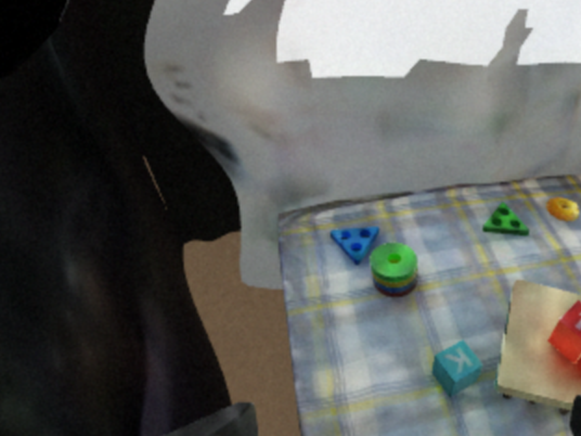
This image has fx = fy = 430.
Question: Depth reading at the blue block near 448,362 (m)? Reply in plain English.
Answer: Roughly 0.302 m from the viewpoint.

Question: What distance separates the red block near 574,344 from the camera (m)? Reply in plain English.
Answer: The depth is 0.251 m.

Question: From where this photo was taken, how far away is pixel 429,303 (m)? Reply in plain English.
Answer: I'd estimate 0.382 m.

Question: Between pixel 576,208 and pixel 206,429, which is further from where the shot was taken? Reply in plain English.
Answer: Pixel 576,208 is farther.

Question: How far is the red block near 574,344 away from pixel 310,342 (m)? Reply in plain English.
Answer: Best guess: 0.225 m.

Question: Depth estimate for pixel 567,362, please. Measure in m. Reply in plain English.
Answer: That's 0.260 m.

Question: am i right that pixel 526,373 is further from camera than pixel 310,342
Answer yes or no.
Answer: No

